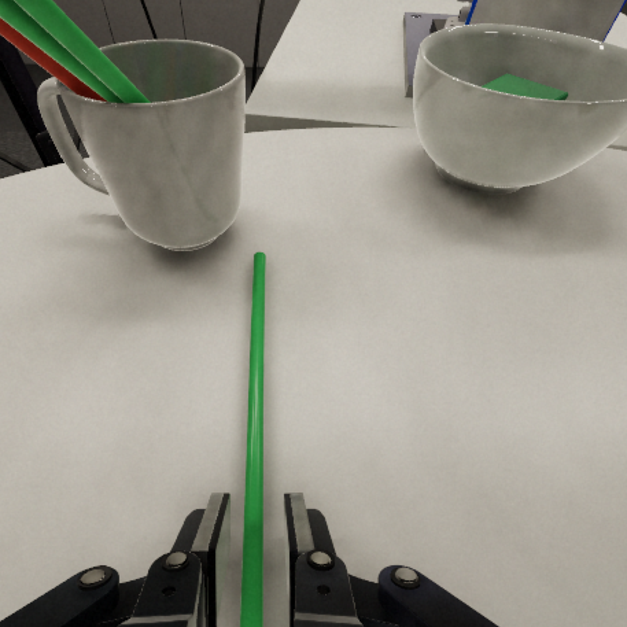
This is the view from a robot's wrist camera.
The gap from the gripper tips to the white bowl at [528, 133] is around 0.26 meters.
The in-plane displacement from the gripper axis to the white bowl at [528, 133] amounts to 0.16 meters right and 0.19 meters up.
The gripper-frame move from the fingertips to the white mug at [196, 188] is 0.03 meters left, 0.15 meters up and 0.06 meters forward.
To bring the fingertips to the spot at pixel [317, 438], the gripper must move 0.03 meters right, 0.02 meters up and 0.03 meters forward.
